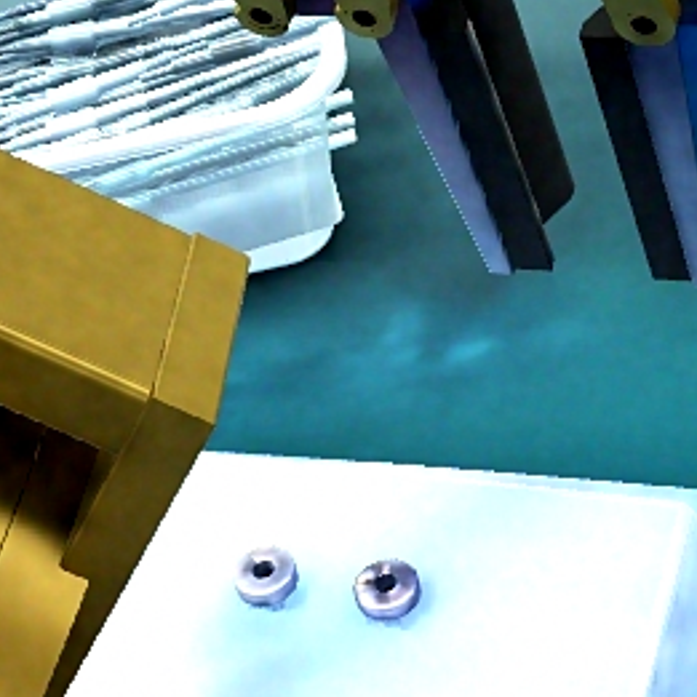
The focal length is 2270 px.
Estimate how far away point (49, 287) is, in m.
0.219
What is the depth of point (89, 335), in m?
0.215
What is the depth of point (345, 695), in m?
0.481
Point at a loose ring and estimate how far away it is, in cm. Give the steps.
Location: (391, 604)
Edge pixels: (355, 597), (418, 581)
Size in the image = √((418 - 355)² + (597 - 581)²) = 65 px
Real size ≈ 1.4 cm
Distance = focal length · real size / size in the image = 2270 · 1.4 / 65 = 48.9 cm
